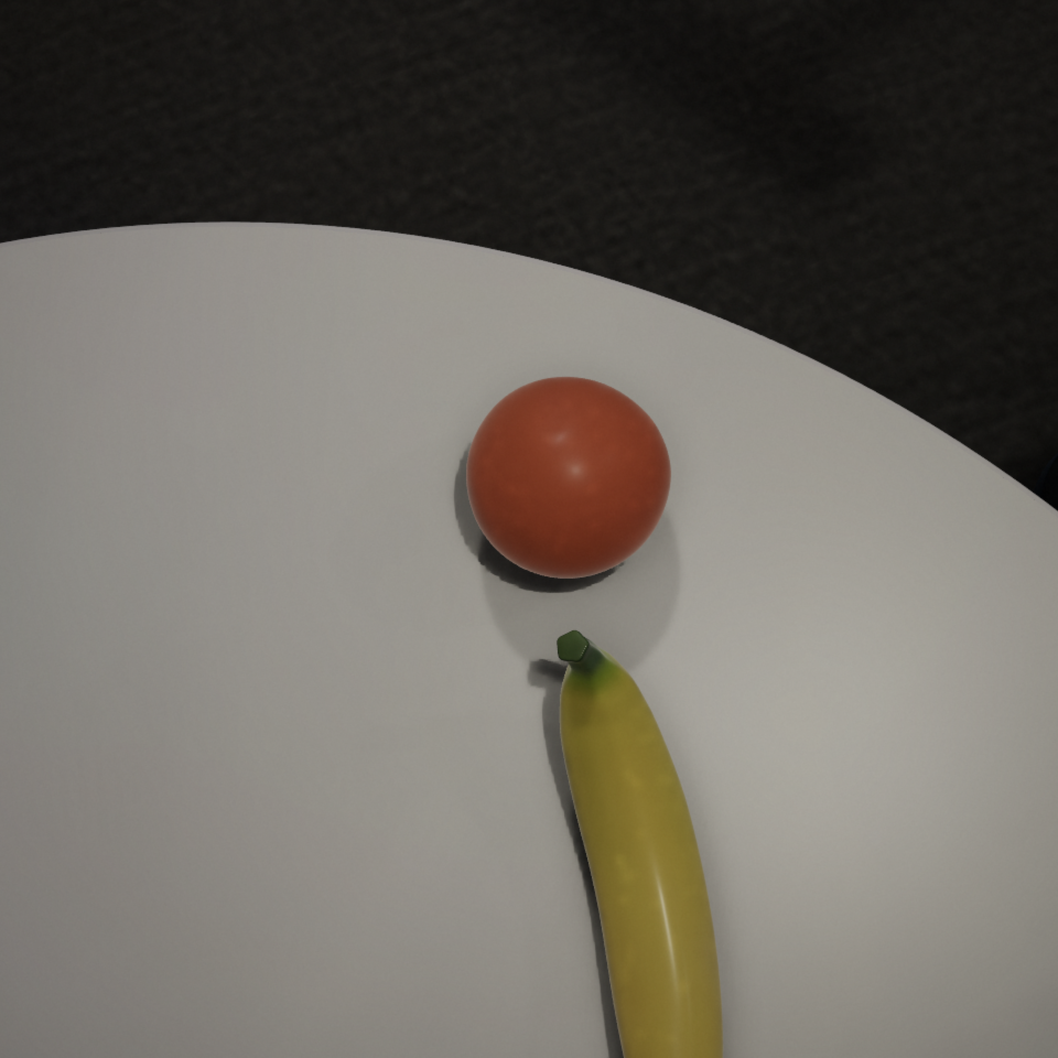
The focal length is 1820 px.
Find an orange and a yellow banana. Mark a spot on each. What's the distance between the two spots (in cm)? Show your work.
Orange: pixel (590, 499), depth ≈ 61.4 cm
Yellow banana: pixel (675, 941), depth ≈ 61.4 cm
Gap across the image ≈ 15.2 cm
Depth gap = 61.4 − 61.4 = 0.0 cm
Straight-line distance = √(gap across the image² + depth gap²) = √(15.2² + 0.0²) = 15.2 cm
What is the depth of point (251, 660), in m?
0.687
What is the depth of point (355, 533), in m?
0.690
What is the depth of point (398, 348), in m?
0.700
